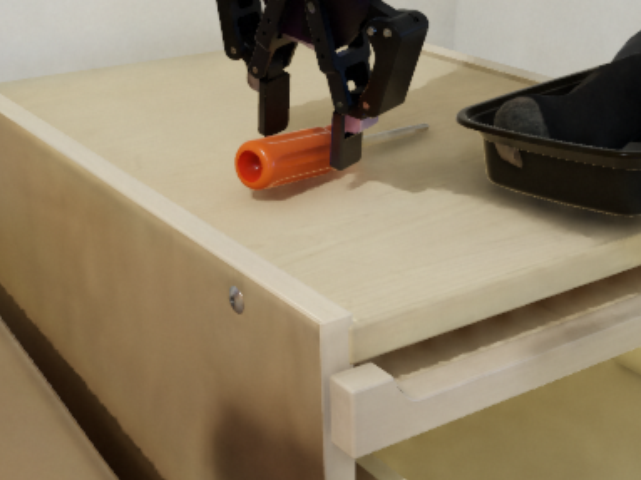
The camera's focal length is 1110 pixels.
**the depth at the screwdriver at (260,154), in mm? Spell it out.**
Six hundred thirty-four millimetres.

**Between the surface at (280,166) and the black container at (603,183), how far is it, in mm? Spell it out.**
One hundred eighty-one millimetres.

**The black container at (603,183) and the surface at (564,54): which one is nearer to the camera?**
The black container at (603,183).

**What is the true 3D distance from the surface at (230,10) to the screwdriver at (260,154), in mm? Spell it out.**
Ninety-one millimetres.

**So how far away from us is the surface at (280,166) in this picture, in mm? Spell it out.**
Six hundred forty millimetres.

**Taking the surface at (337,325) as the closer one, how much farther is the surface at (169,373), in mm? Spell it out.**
One hundred sixty-four millimetres.

